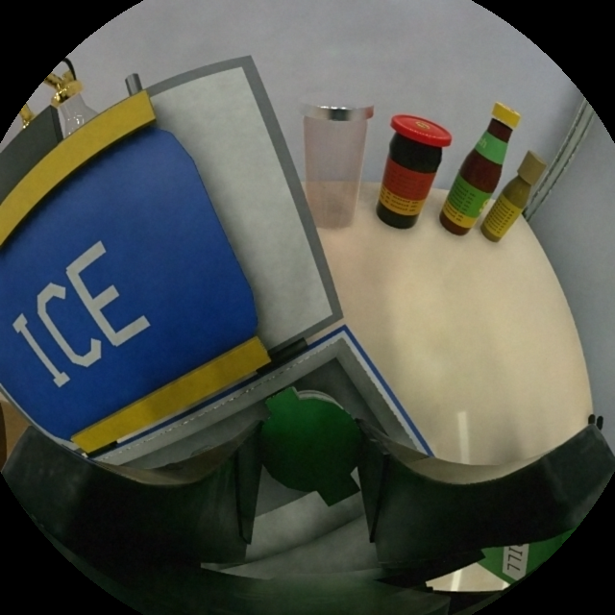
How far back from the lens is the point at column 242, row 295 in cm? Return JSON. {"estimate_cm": 9.3}
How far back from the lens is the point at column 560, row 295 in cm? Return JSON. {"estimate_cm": 23.5}
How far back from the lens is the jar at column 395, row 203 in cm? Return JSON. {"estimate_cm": 24.8}
